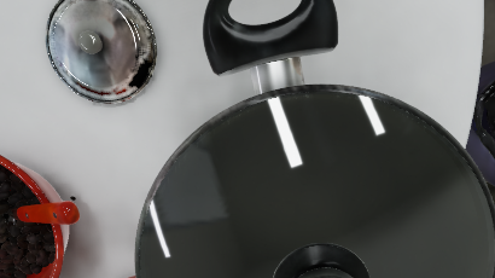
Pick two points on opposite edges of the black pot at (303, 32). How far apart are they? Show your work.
True span ~ 7.9 cm
Edges: (203, 30), (338, 30)
Span in pixels = 338 - 203 = 135 px
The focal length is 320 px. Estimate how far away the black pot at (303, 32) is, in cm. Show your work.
Distance = focal length * true span / span in pixels = 320 * 7.9 / 135 = 18.7 cm
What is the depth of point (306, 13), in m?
0.181
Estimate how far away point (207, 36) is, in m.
0.185
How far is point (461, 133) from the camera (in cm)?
30.3
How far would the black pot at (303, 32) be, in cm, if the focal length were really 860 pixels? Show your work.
Distance = focal length * true span / span in pixels = 860 * 7.9 / 135 = 50.3 cm
